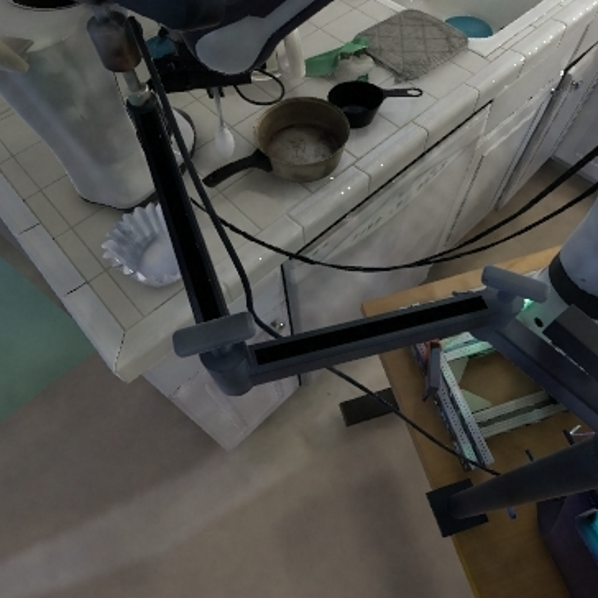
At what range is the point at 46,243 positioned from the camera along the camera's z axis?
0.728 metres

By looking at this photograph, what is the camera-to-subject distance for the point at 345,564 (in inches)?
51.63

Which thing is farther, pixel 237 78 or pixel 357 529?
pixel 357 529

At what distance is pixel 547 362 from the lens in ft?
0.962

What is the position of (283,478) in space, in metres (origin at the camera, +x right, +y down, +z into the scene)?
(-0.045, 0.541, 1.417)

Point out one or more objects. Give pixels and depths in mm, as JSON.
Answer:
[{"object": "gray pot holder", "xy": [424, 38], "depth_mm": 919}, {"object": "metal pan", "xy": [309, 143], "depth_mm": 801}, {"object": "white cabinet door", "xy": [570, 94], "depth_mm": 1322}]

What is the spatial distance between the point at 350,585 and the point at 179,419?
2.278ft

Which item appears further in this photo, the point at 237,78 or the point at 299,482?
the point at 299,482

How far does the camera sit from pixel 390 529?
1.343m

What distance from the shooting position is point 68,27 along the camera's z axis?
1.612 ft

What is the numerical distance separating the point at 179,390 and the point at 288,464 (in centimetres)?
71.1

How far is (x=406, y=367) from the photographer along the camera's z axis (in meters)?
0.784

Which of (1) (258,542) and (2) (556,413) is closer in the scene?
(2) (556,413)

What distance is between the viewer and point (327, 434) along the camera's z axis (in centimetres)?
146.8

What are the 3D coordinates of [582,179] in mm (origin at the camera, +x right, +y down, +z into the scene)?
(1222, -517, 1882)

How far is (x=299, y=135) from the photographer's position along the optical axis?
0.812 meters

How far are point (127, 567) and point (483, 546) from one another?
1080 mm

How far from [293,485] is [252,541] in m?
0.185
